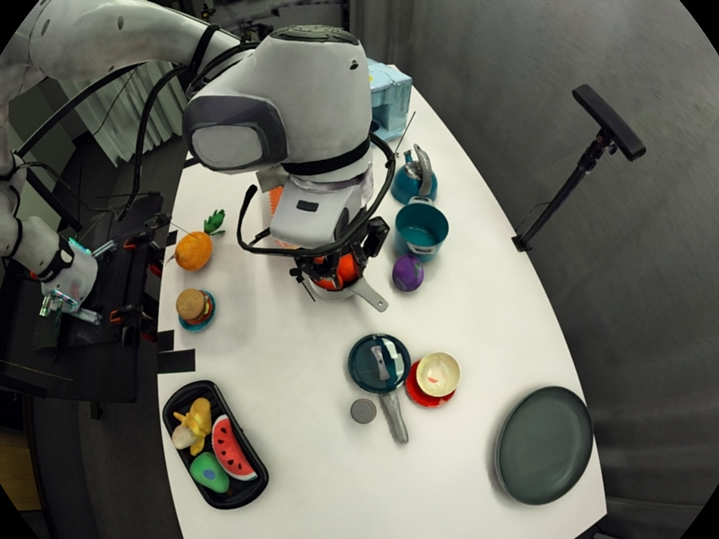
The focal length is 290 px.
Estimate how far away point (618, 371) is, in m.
0.748
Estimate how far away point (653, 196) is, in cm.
51.8
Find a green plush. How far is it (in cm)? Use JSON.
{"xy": [208, 464], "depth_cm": 37.2}
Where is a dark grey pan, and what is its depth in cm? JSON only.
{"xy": [528, 451], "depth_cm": 41.9}
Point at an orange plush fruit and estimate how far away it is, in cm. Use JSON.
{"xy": [195, 254], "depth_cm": 56.7}
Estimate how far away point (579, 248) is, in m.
0.897
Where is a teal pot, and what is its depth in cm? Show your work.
Location: (423, 236)
Edge pixels: (394, 220), (445, 238)
Span in the image = √((445 - 394)² + (238 - 220)²) = 54 px
Actual span ≈ 11.5 cm
Depth = focal length · actual span / span in the image = 290 · 11.5 / 54 = 61.8 cm
